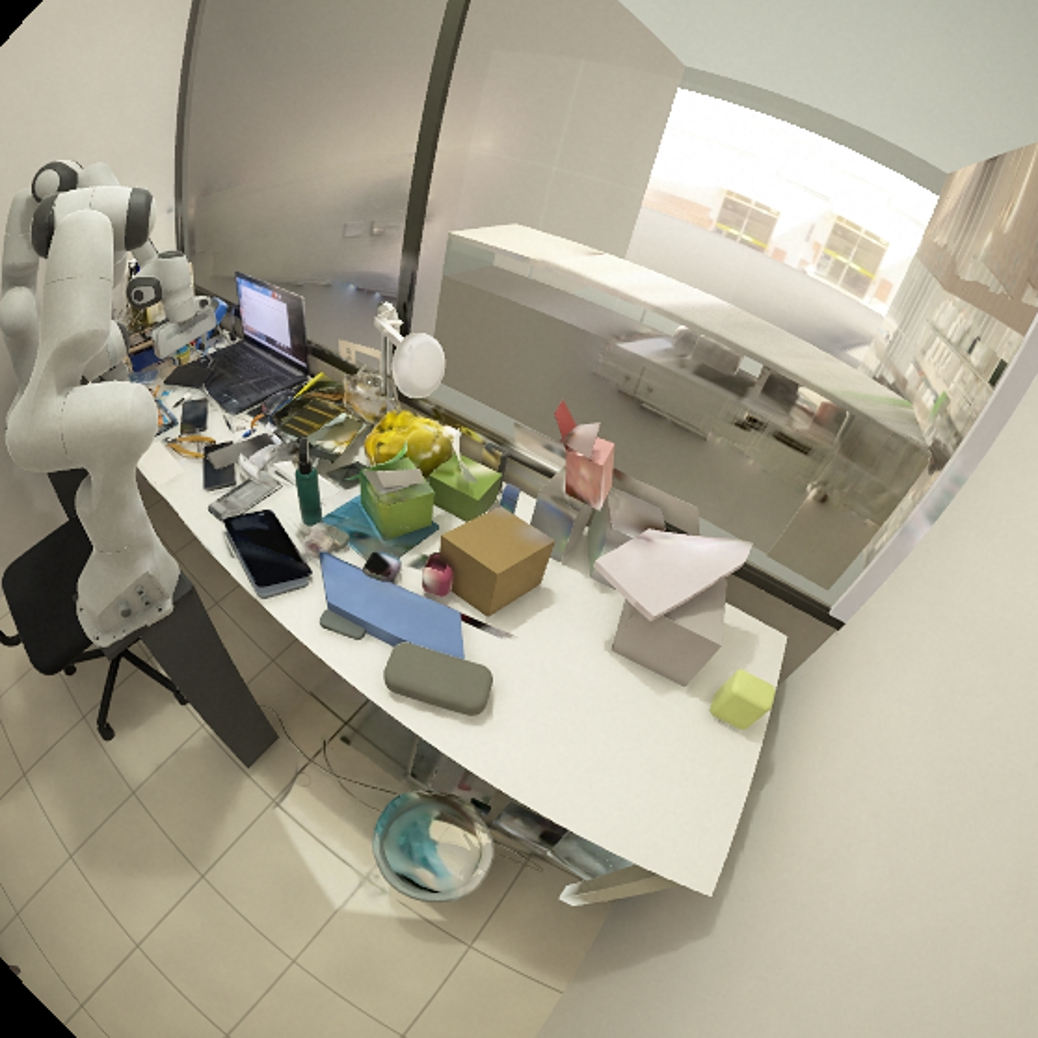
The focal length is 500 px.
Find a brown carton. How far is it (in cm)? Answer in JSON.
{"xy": [505, 568], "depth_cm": 75.9}
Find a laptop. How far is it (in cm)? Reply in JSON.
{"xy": [237, 363], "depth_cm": 117.9}
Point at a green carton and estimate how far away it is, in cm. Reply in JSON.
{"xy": [399, 503], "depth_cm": 84.2}
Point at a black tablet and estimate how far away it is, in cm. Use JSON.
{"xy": [268, 553], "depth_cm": 77.3}
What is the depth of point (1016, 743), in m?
0.287
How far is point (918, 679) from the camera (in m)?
0.521
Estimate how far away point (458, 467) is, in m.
0.985
